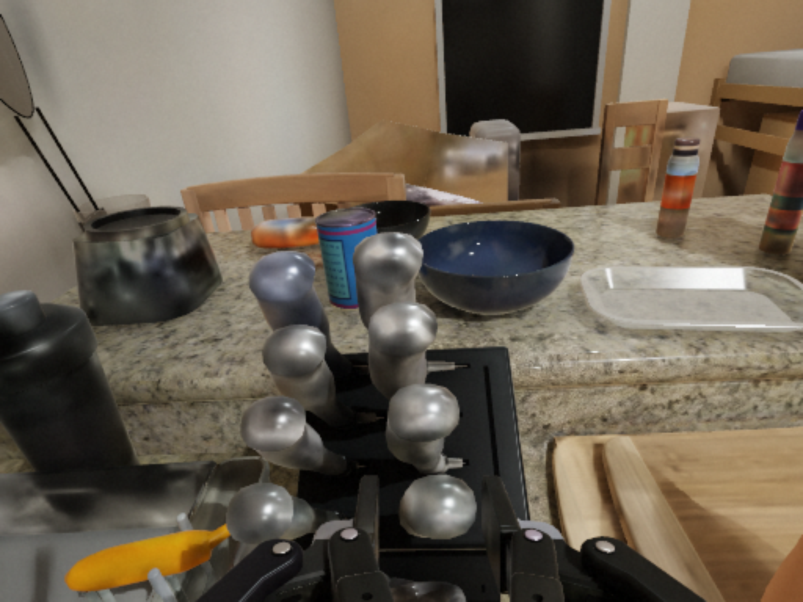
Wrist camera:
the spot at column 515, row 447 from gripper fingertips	3.8 inches
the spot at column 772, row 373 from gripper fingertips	16.8 inches
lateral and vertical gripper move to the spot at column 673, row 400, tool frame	10.4 inches right, 1.9 inches down
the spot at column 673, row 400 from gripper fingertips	15.6 inches
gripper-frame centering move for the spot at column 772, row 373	13.4 inches right, 0.5 inches down
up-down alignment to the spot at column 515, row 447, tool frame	0.5 inches down
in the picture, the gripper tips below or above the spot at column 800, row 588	above
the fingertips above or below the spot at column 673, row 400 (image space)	below
